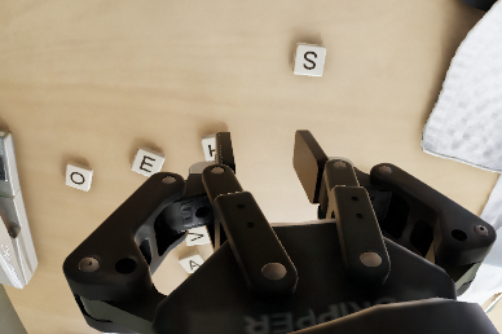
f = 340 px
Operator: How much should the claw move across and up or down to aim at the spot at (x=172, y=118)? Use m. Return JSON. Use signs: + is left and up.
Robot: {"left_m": 0.05, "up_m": 0.00}
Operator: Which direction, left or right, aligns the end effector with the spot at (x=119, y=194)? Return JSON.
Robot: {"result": "left"}
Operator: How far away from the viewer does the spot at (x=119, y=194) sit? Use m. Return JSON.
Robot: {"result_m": 0.23}
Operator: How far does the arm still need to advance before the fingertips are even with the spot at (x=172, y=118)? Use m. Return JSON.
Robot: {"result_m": 0.04}
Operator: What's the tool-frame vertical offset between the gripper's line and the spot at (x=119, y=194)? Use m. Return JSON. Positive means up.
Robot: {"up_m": -0.06}
